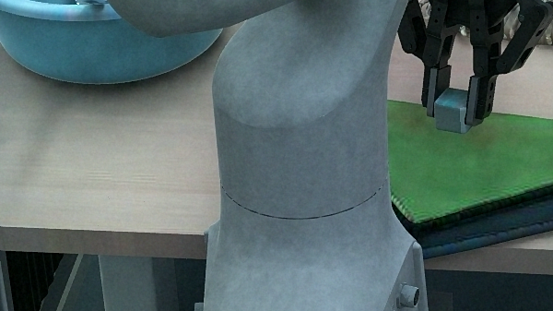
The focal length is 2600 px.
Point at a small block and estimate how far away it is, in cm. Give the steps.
Pixel: (443, 115)
Endpoints: (452, 87), (452, 131)
Size in pixels = 131 − 87 = 44 px
Actual size ≈ 3.3 cm
Depth = focal length × actual size ÷ size in pixels = 2600 × 3.3 ÷ 44 = 195.0 cm
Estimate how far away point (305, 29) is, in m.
1.618
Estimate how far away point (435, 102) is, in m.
1.920
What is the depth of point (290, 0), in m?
1.564
